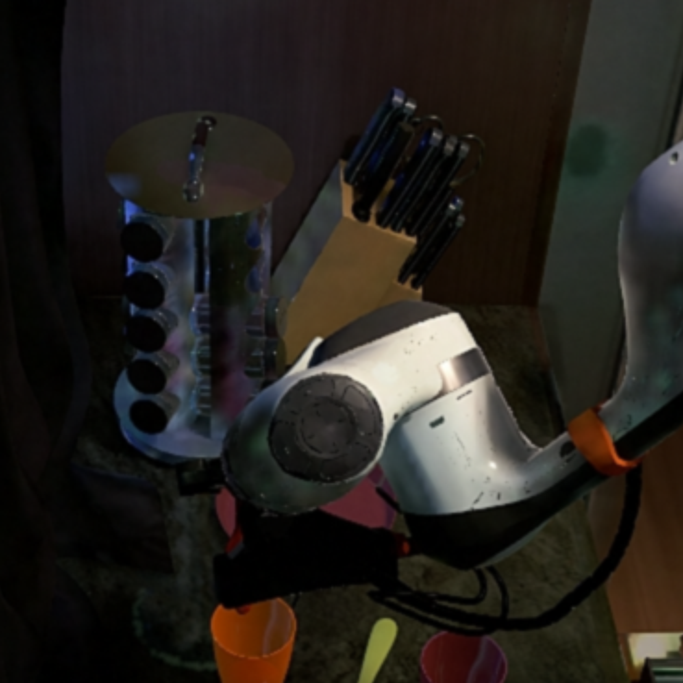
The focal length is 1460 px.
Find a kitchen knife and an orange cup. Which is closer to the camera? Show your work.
Kitchen knife: at (432, 173), depth ≈ 152.4 cm
Orange cup: at (256, 652), depth ≈ 136.5 cm
Comparison: 136.5 < 152.4
Answer: orange cup
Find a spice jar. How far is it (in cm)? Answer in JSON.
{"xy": [152, 365], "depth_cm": 146.8}
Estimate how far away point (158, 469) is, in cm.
155.7
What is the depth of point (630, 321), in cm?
86.1
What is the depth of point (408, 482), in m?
0.953
